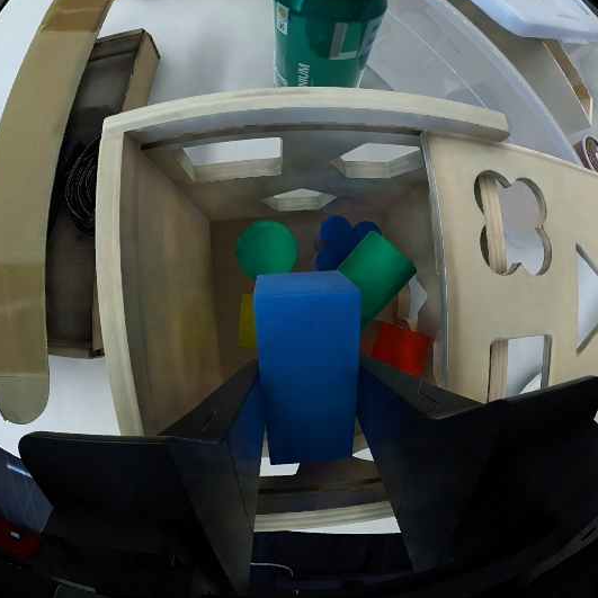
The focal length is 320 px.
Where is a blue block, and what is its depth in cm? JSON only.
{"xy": [311, 347], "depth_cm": 8.8}
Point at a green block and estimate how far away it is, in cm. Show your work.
Position in the image: (271, 237)
Edges: (235, 256), (296, 240)
Apparent span = √((296 − 235)² + (256 − 240)²) = 63 px
True span ≈ 2.9 cm
Depth = focal length × true span ÷ apparent span = 320 × 2.9 ÷ 63 = 14.7 cm
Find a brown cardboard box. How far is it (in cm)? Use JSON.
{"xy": [20, 198], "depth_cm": 10.2}
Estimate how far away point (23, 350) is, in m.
0.11
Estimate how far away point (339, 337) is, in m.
0.09
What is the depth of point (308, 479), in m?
0.11
